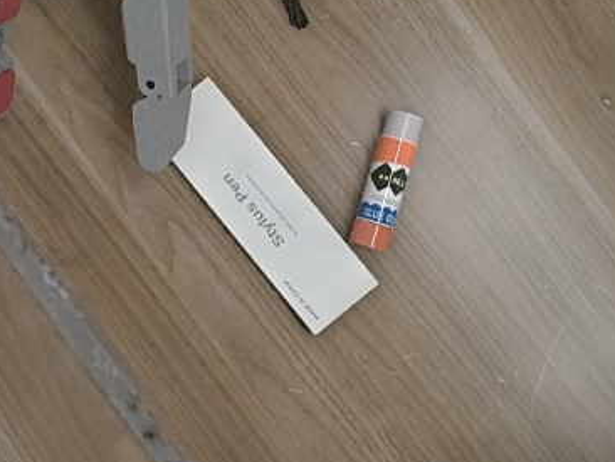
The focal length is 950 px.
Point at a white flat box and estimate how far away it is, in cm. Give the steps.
Location: (326, 289)
Endpoints: (230, 231), (293, 179)
Size in pixels = √((293 - 230)² + (231 - 179)²) = 82 px
Actual size ≈ 5.8 cm
Depth = focal length · actual size / size in pixels = 950 · 5.8 / 82 = 67.2 cm
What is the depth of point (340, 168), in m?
0.680
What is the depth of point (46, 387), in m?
0.693
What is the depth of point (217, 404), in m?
0.684
